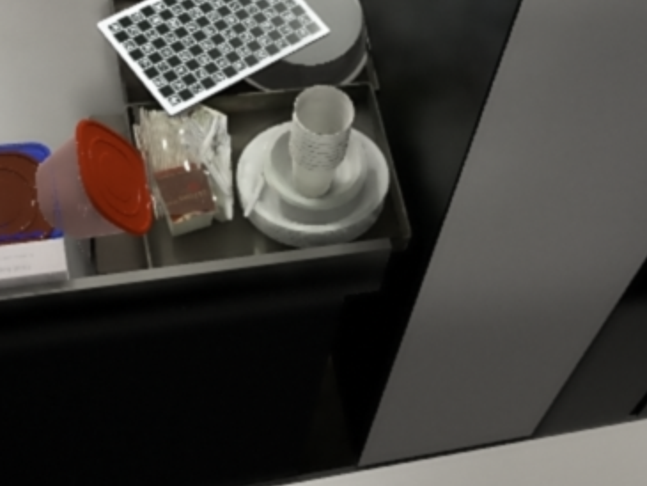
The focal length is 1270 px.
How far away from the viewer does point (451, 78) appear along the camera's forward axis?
170.3 cm

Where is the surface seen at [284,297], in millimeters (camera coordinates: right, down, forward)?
(-58, 82, 1941)

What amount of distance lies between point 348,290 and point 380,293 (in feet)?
1.096

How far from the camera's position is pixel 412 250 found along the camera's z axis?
2028 mm

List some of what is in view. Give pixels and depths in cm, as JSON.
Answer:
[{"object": "checkered calibration board", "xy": [188, 47], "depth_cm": 199.5}, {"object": "round container", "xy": [54, 183], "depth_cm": 180.6}]

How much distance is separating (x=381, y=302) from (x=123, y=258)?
1.870 feet

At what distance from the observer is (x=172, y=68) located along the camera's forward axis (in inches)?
77.67

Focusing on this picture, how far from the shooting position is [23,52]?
208.5 cm

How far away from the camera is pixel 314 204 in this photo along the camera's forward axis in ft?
6.114

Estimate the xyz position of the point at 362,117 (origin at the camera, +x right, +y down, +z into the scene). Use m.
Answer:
(0.063, -0.200, 2.043)

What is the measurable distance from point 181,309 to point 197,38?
42.7 cm

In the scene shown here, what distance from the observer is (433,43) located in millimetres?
1764

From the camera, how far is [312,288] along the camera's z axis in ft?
6.348

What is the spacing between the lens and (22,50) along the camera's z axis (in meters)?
2.086

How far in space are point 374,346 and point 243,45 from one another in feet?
2.200
